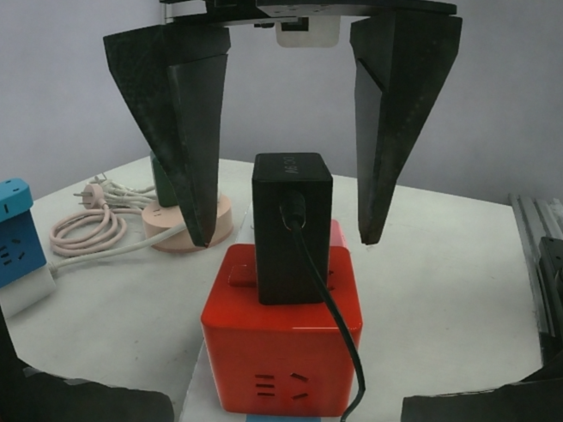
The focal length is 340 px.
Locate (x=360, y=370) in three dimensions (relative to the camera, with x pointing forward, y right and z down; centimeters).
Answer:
(9.8, 2.4, 5.1)

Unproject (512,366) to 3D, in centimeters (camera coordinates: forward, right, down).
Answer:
(17.6, 15.6, 10.7)

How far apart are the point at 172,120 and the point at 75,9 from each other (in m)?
0.659

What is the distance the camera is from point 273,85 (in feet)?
2.058

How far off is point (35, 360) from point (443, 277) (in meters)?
0.345

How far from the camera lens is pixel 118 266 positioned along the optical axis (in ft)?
1.020

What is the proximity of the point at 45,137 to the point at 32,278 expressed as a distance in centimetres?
41.0

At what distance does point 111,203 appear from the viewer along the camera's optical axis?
0.452m

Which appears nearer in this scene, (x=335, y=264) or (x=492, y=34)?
(x=335, y=264)

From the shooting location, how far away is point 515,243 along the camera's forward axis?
0.323 meters

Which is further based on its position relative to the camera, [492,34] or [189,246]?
[492,34]

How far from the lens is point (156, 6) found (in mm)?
667

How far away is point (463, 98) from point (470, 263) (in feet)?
0.997

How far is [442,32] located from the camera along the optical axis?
0.081 meters

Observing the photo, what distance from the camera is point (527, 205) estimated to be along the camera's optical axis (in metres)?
0.428

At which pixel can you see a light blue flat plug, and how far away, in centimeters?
(8,197), 19.6 centimeters

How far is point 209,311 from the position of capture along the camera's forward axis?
0.120 meters
